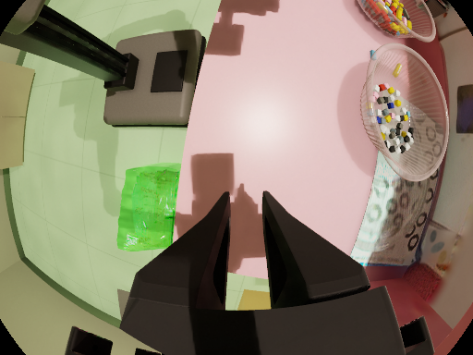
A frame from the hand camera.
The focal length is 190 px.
L/R offset to pixel (419, 232) from the tips?
Right by 33.0 centimeters.
In the photo, does the clear bead bowl at (388, 27) appear to the left of the hand?
No.
How far are you from pixel (369, 237)? Measure from the fingertips.
About 23.0 centimeters.
Fingertips to pixel (395, 175), what's the distance?
About 24.3 centimeters.
Given the gripper's current pointing direction, how far ahead of the fingertips is the clear bead bowl at (388, 27)?
About 16.2 centimeters.
What distance along the pointing axis separates the jaws from pixel (419, 232)?
About 3.9 centimeters.
